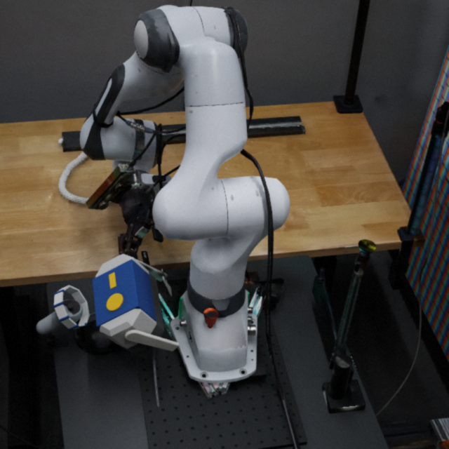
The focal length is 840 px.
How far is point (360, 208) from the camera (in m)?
2.155
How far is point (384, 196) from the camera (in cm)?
219.2
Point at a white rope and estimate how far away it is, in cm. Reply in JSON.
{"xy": [66, 174], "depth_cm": 217.8}
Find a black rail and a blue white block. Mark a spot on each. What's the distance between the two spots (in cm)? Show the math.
Black rail: pixel (273, 125), depth ≈ 238.0 cm
Blue white block: pixel (130, 301), depth ≈ 159.2 cm
Gap across the image ≈ 53.2 cm
Depth gap = 238.0 − 159.2 = 78.8 cm
Straight-line distance = √(gap across the image² + depth gap²) = √(53.2² + 78.8²) = 95.1 cm
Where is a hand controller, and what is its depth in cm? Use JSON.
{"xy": [59, 318], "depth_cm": 168.3}
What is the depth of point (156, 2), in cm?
234.2
